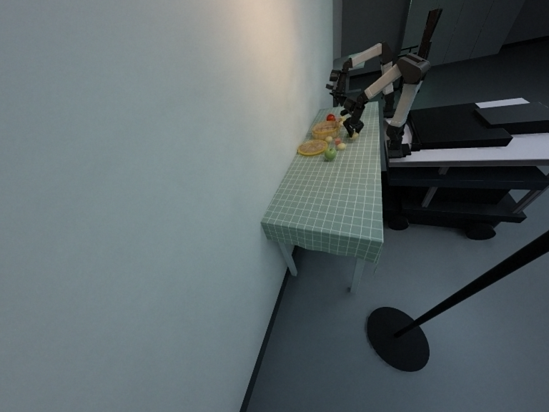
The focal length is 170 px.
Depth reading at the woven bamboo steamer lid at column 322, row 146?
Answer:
About 48.0 inches.
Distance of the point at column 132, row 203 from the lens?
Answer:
Roughly 14.2 inches from the viewpoint.
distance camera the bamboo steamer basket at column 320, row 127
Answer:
I'd say 56.6 inches.
